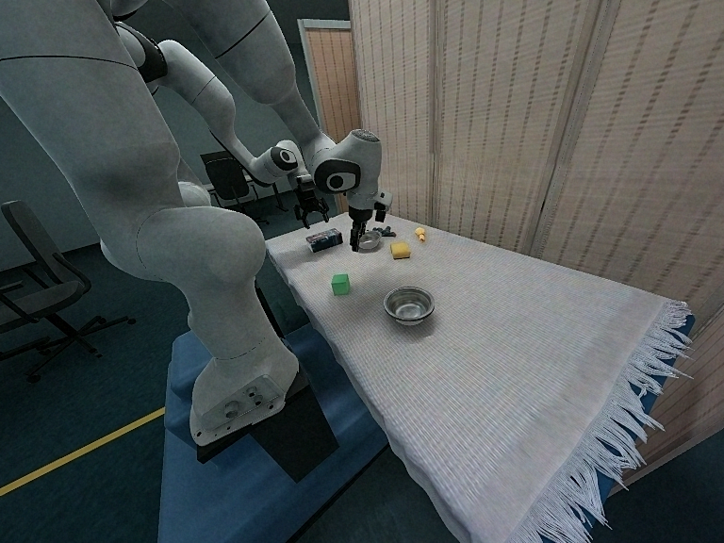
### Compute the depth of pixel (265,23) in camera coordinates.
I'd say 309 mm.

### What is the distance between the camera and the steel bowl seen at (413,307)?
629 mm, roughly.

### How far off is pixel (295,286) from whoever took this picture?
Estimated at 830 mm.

### How far is pixel (719,332) from where the picture was taken?
Looks like 581 mm.

### What is the distance between the camera and pixel (213,101)?
It's 623 mm away.

